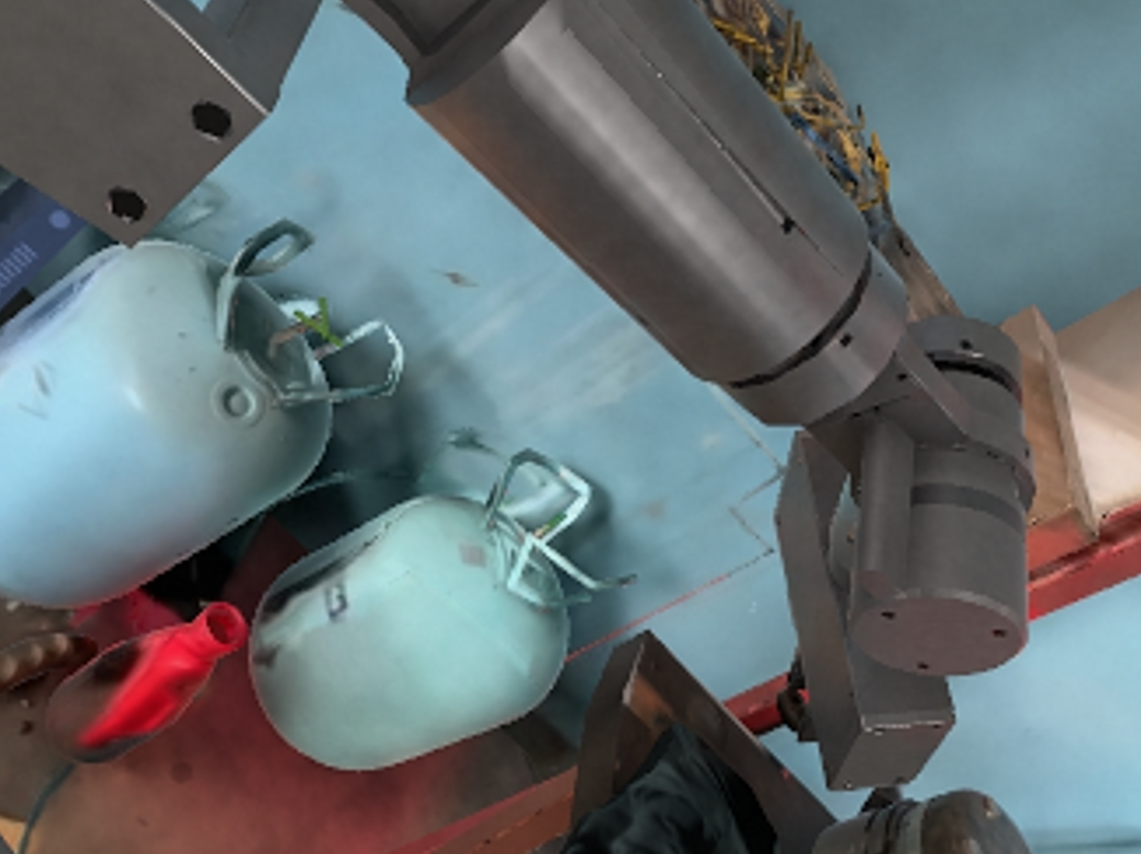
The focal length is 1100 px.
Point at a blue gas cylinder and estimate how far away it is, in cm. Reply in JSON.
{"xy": [162, 379], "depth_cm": 85.0}
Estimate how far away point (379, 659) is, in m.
0.997
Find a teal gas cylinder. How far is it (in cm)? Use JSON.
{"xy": [355, 638], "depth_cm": 100.3}
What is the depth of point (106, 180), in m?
0.149
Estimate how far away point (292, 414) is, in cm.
92.8
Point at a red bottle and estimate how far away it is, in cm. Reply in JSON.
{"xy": [141, 694], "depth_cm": 92.6}
